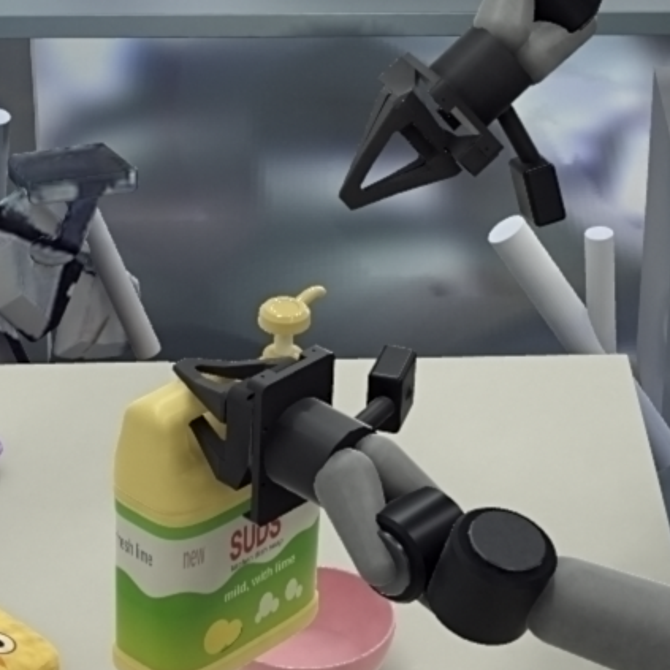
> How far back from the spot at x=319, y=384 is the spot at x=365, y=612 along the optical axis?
0.39 m.
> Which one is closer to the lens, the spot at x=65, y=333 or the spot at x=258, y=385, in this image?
The spot at x=258, y=385.
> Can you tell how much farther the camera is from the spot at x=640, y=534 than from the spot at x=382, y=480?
0.56 m.
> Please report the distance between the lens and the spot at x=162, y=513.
1.81 m.
